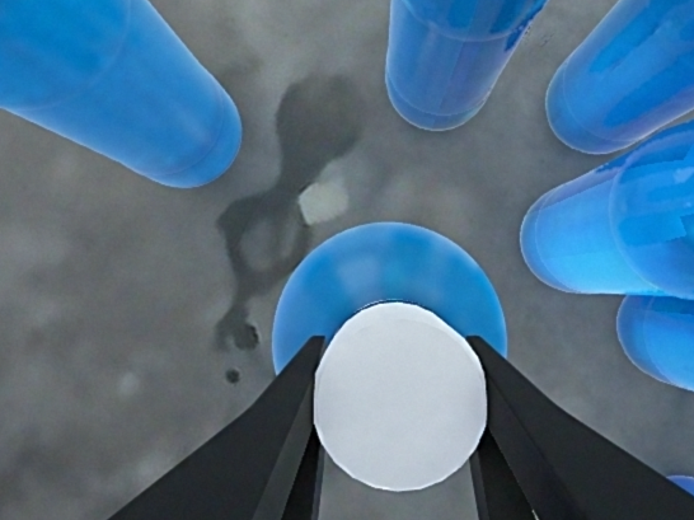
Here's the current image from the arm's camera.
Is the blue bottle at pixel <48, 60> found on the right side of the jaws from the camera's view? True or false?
false

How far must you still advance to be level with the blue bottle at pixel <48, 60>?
Something like 3.7 in.

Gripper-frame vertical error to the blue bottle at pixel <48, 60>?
It's 1.7 in up in the gripper's frame.

